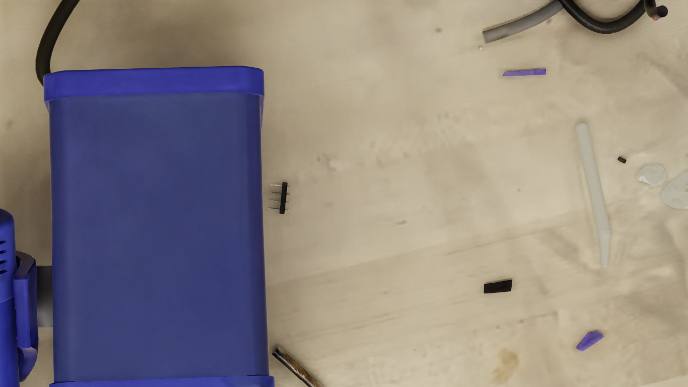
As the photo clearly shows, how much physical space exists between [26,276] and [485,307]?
0.833ft

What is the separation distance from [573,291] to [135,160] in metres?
0.259

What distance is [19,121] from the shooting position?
134.0 centimetres

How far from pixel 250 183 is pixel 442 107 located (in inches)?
7.03

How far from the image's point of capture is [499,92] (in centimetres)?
135.3

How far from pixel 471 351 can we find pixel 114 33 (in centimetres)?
24.0

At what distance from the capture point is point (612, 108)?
1.354m

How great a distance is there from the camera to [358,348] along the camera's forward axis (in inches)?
52.39

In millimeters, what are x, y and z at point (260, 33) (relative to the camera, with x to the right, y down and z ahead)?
(-42, -81, 1352)

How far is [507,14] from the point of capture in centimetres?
135.9

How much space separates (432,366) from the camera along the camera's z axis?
133.1cm

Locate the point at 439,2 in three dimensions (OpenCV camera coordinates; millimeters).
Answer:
(48, -96, 1358)

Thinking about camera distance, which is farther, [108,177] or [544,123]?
[544,123]

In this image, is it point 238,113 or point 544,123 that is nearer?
point 238,113

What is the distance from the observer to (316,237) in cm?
133.8

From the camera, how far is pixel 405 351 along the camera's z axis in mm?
1332

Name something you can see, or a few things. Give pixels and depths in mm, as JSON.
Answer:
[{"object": "white plastic stick", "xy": [597, 208], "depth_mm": 1339}, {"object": "black offcut", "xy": [495, 288], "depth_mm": 1336}]
